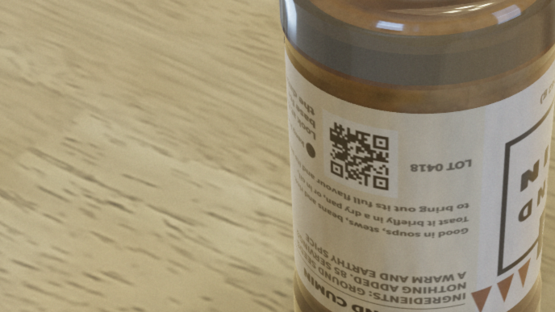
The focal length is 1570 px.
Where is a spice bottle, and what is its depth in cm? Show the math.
Location: (444, 208)
Edges: (292, 205), (545, 205)
Span in the image = 545 - 292 = 253 px
Physical span: about 4.2 cm
Distance from the camera = focal length * physical span / span in the image = 1570 * 4.2 / 253 = 26.1 cm
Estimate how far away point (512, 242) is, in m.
0.259
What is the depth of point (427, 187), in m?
0.245
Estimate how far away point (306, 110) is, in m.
0.248
